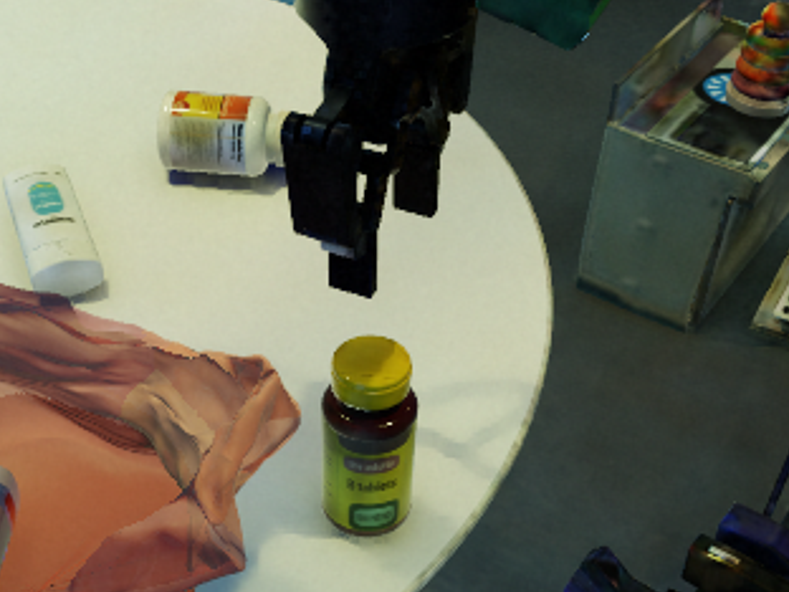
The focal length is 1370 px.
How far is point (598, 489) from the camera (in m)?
2.23
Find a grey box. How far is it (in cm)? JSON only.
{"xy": [678, 135], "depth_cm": 235.3}
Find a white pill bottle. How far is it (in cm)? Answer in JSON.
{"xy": [185, 127], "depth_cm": 95.7}
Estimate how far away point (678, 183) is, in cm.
236.1
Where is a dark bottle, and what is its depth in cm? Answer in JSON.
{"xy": [350, 481], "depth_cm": 70.6}
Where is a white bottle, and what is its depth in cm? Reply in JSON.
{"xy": [29, 198], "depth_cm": 92.0}
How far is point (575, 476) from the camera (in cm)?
225.0
